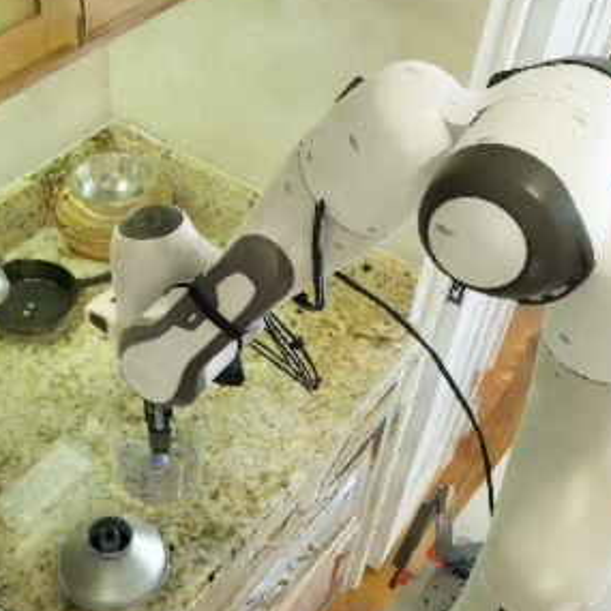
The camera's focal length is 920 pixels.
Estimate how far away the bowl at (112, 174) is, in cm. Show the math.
Real span: about 13.6 cm
Edges: (70, 185), (155, 185)
Span in pixels = 155 - 70 = 85 px
Depth = focal length * real span / span in pixels = 920 * 13.6 / 85 = 147.2 cm
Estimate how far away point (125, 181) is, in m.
1.525
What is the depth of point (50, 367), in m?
1.366
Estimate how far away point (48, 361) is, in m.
1.374
